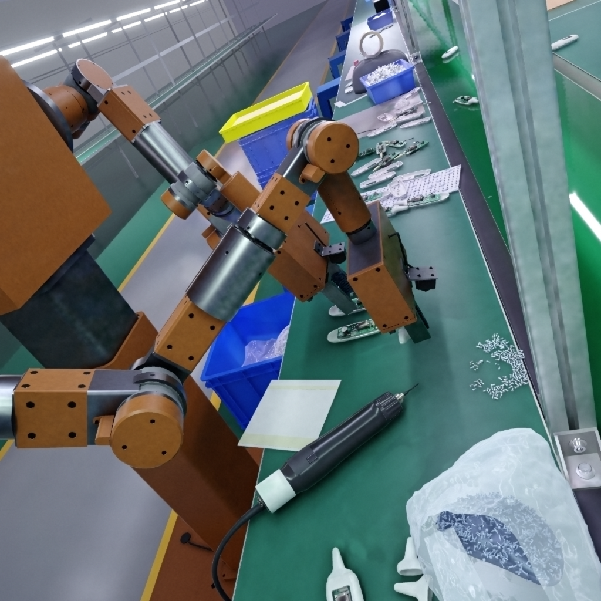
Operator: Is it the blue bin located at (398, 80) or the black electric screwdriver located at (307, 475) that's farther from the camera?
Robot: blue bin
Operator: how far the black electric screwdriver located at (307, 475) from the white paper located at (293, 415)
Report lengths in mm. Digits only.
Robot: 137
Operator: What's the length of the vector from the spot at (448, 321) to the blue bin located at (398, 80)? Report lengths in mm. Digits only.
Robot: 1326
